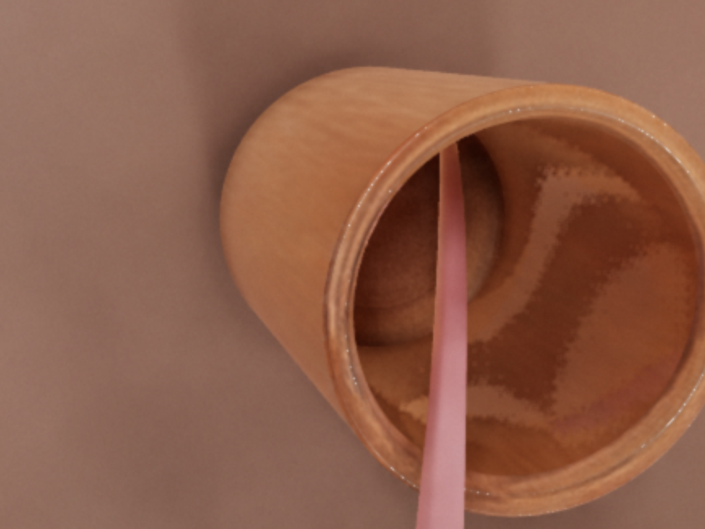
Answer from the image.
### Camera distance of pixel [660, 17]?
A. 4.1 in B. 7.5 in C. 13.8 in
C.

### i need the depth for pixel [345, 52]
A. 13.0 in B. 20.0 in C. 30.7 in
A.

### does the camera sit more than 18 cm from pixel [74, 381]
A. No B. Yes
B.

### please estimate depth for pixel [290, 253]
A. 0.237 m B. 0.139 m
A.

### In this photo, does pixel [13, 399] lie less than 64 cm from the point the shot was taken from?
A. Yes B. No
A.

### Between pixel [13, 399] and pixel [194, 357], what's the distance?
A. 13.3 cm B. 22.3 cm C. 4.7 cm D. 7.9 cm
C.

